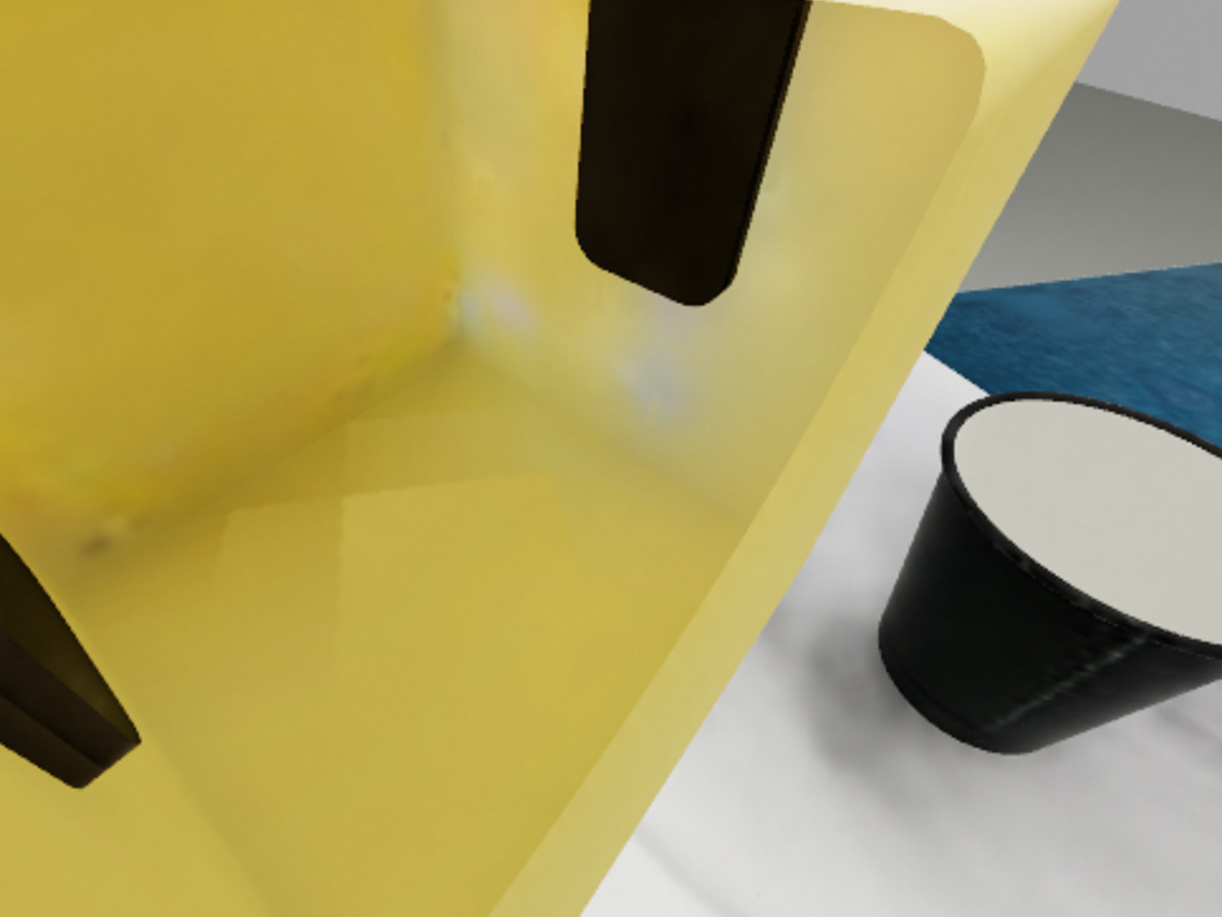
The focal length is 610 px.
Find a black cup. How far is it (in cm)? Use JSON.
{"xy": [1081, 569], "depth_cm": 20.6}
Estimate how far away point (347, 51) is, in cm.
7.3
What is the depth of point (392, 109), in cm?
8.1
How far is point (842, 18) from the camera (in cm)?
5.2
